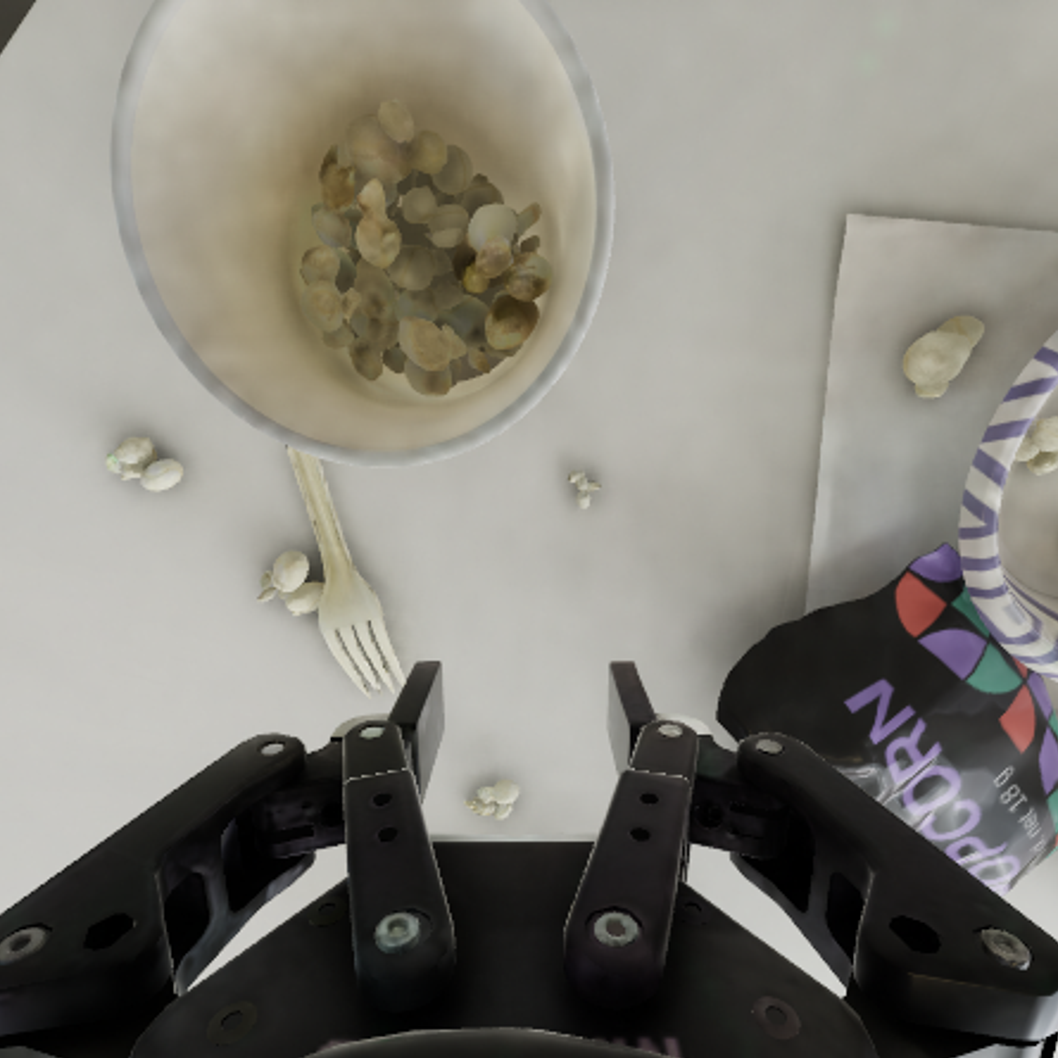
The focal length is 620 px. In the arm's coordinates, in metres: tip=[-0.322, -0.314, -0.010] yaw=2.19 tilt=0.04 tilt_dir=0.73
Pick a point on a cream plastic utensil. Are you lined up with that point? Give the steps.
Cream plastic utensil: at (343, 593)
Where the gripper would land: (527, 596)
Gap right in the picture: about -0.071 m
Gap up in the picture: about 0.005 m
Picture right, in the arm's axes = (cos(yaw), sin(yaw)) = (cos(2.19), sin(2.19)) = (-0.580, 0.814)
Picture up, in the arm's axes = (-sin(yaw), cos(yaw)) = (-0.814, -0.580)
Move = gap right * picture right + gap up * picture up = -0.071 * (-0.580, 0.814) + 0.005 * (-0.814, -0.580) = (0.037, -0.061) m
Goal = tip + move = (-0.322, -0.314) + (0.037, -0.061) = (-0.285, -0.375) m
Distance to move = sqrt(0.037^2 + (-0.061)^2) = 0.071 m
Lined up (within 0.02 m)? 0.071 >= 0.02, so no
